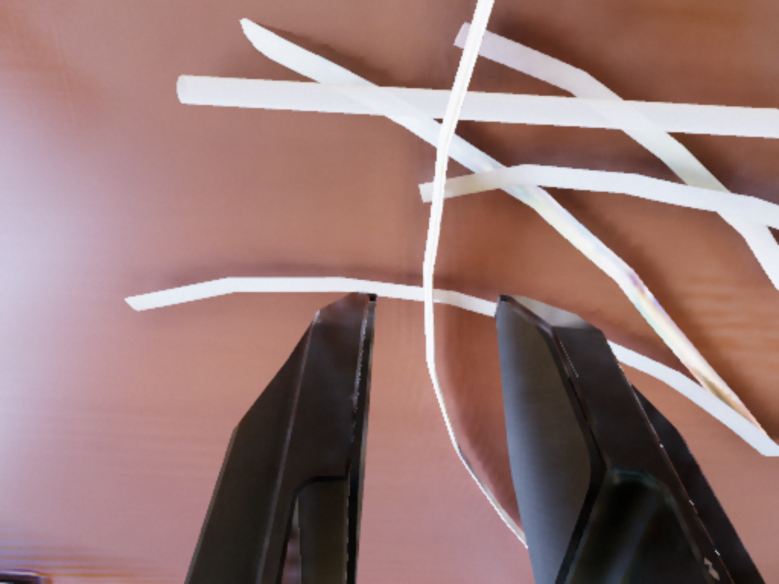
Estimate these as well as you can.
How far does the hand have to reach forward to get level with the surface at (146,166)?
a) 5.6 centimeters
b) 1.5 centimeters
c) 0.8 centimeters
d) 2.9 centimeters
d
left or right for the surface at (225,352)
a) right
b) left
b
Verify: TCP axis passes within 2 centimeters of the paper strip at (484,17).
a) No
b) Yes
a
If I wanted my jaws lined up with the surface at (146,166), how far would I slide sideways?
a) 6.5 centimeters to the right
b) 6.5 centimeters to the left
b
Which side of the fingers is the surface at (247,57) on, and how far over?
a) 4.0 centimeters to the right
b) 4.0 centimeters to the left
b
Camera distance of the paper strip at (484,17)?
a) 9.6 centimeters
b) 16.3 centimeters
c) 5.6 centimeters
a
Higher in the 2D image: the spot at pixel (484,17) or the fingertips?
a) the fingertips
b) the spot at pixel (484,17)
b
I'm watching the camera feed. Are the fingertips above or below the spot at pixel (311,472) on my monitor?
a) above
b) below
a
